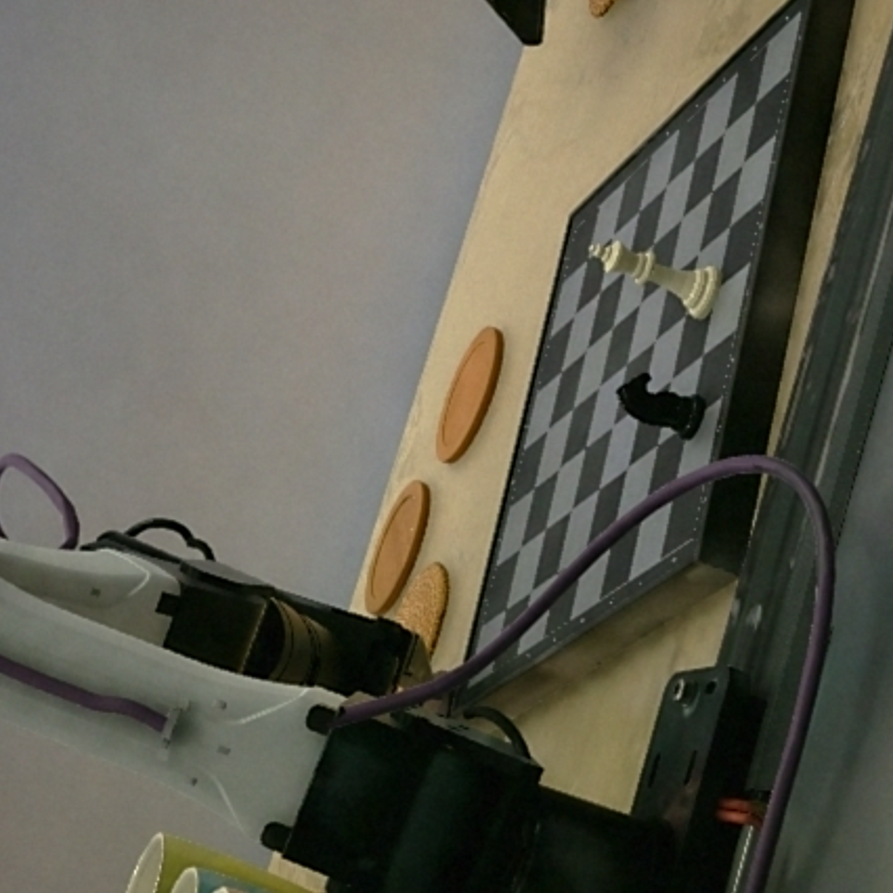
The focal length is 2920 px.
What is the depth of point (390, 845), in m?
1.168
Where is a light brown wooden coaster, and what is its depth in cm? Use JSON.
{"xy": [460, 434], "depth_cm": 182.0}
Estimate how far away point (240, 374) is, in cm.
200.2
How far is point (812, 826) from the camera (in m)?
1.112
